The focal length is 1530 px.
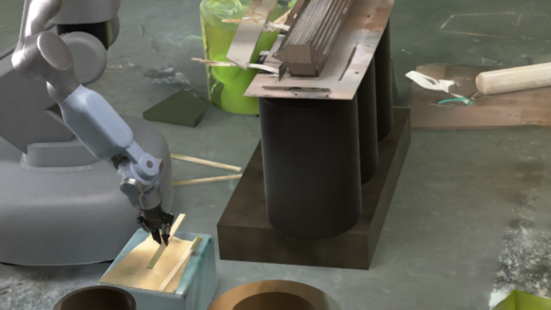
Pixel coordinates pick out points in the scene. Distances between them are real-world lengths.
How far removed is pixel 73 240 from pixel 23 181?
213 millimetres

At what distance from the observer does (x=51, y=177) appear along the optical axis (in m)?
4.092

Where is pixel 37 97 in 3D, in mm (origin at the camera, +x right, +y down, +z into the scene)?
(-628, -152, 4047)

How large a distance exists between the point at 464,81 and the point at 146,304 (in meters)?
1.673

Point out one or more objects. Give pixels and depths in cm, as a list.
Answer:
- pale wooden slat (175,270): 382.5 cm
- off-white cylinder (522,81): 490.3 cm
- pale board (260,12): 421.6 cm
- white cloth (429,84): 499.1 cm
- flat slotted panel (349,72): 392.7 cm
- dark board (193,108): 494.6 cm

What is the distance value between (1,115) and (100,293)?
0.910 m

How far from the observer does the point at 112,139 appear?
355.5 centimetres

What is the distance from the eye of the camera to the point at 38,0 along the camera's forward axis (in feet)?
11.736

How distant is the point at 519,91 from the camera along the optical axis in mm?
4936

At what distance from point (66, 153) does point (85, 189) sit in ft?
0.425

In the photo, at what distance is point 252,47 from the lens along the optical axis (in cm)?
402.8

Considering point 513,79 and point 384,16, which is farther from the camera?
point 513,79

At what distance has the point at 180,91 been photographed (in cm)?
506.6

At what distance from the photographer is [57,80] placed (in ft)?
11.533

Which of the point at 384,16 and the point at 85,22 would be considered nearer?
the point at 85,22

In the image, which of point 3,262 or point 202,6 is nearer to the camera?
point 3,262

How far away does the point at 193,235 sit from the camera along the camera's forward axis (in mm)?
3990

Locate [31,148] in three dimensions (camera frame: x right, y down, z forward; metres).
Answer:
(-0.655, -0.018, 4.113)
